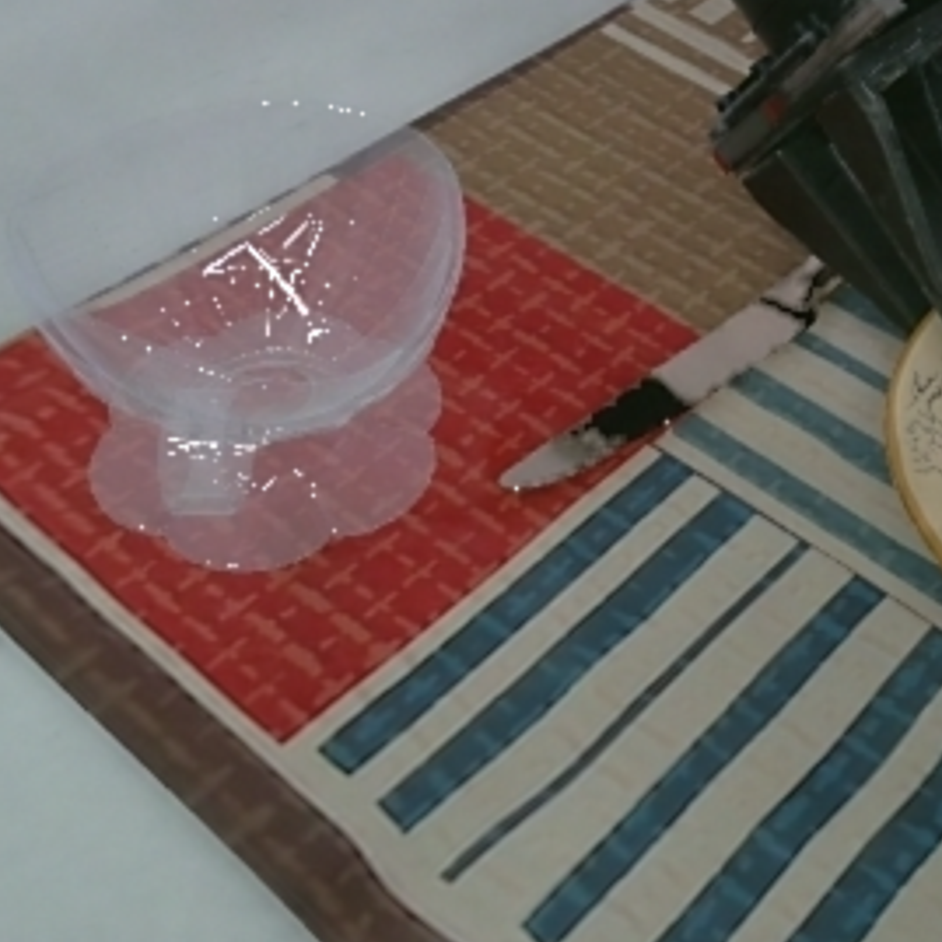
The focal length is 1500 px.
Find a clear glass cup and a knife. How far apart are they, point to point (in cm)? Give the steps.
Clear glass cup: at (250, 250), depth ≈ 41.8 cm
Knife: at (576, 446), depth ≈ 41.2 cm
Offset in the image plane ≈ 10.6 cm
Depth offset = 41.8 - 41.2 = 0.6 cm
Distance = sqrt(offset in the image plane^2 + depth offset^2) = sqrt(10.6^2 + 0.6^2) = 10.6 cm
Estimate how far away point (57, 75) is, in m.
0.559
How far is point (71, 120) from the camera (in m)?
0.537
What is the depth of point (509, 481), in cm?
40.0
